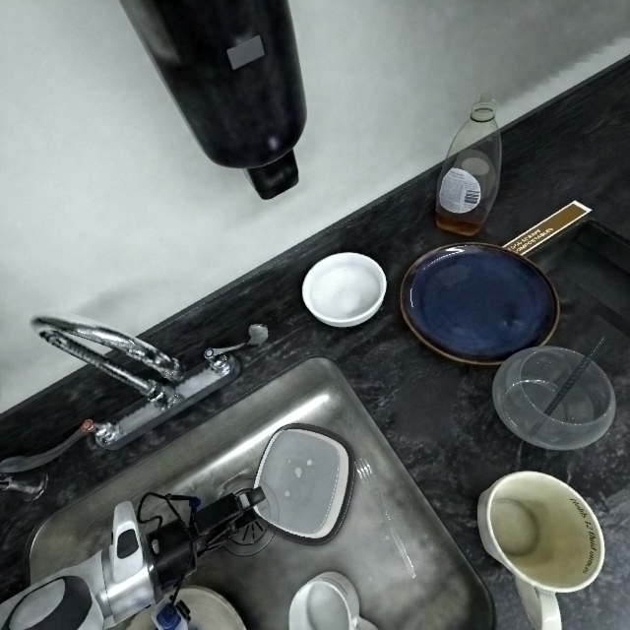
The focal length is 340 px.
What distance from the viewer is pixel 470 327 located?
52.0cm

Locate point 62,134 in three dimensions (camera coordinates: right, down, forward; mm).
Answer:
(-227, -163, 308)

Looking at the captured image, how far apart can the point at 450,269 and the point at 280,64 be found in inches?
16.78

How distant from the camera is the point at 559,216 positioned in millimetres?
606

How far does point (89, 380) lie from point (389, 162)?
0.568 metres

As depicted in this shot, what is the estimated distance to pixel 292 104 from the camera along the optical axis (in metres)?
0.288

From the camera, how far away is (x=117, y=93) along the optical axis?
0.307m

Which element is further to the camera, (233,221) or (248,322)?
(248,322)

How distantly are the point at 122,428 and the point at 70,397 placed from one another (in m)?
0.092

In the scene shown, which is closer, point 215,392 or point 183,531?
point 183,531

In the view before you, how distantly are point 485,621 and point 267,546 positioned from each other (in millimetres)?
326

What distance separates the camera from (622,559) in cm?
36.7

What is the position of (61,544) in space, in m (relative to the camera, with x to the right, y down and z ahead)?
(-0.403, 0.366, 0.545)

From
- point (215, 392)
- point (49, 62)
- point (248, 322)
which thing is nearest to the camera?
point (49, 62)

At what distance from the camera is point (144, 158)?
13.99 inches

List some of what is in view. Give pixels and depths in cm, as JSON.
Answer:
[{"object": "small white bowl", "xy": [340, 304], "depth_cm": 59.2}, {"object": "soap bottle", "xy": [468, 162], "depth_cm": 51.0}, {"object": "spout", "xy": [53, 328], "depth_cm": 29.7}, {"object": "food tub", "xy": [296, 463], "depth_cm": 56.3}, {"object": "cream mug", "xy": [517, 527], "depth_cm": 39.2}]

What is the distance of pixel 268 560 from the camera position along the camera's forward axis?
55.7 cm

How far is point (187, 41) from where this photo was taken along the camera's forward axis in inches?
8.90
